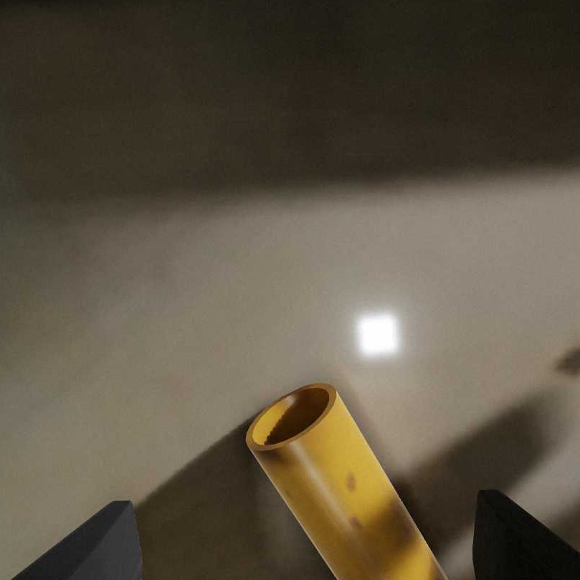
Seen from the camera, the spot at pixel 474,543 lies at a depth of 11 centimetres.
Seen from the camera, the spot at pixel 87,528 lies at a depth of 10 centimetres.
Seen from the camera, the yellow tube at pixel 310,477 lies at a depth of 13 centimetres.
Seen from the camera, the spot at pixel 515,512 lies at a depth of 10 centimetres.
